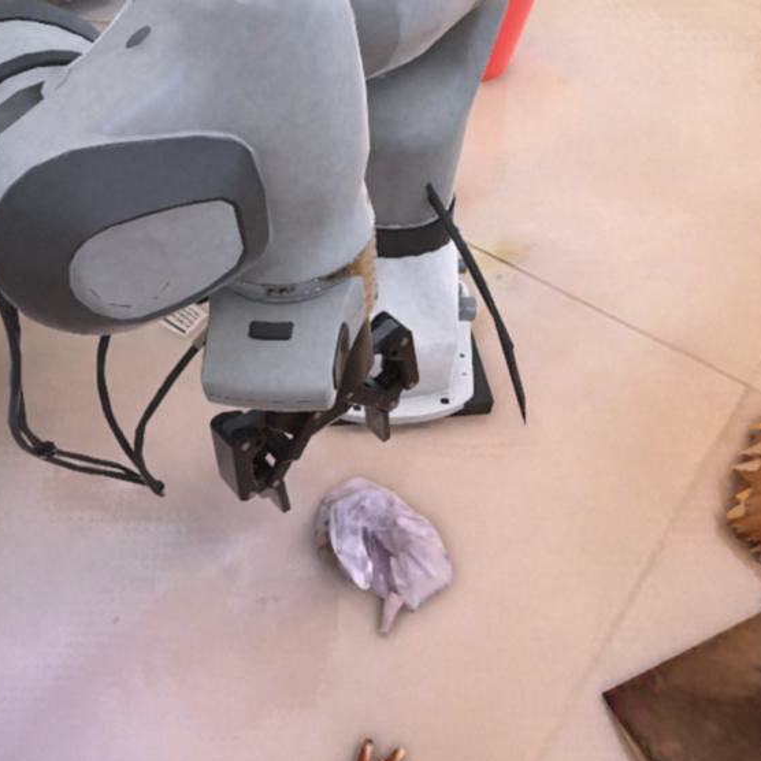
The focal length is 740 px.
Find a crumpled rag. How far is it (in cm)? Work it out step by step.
Position in the image: (414, 549)
Opposite edges: (334, 488), (425, 601)
Span in pixels = √((425 - 334)² + (601 - 488)²) = 145 px
Physical span ≈ 11.6 cm
Distance = focal length · physical span / span in pixels = 740 · 11.6 / 145 = 59.2 cm
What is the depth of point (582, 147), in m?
0.948
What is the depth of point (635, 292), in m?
0.789
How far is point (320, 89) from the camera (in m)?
0.287
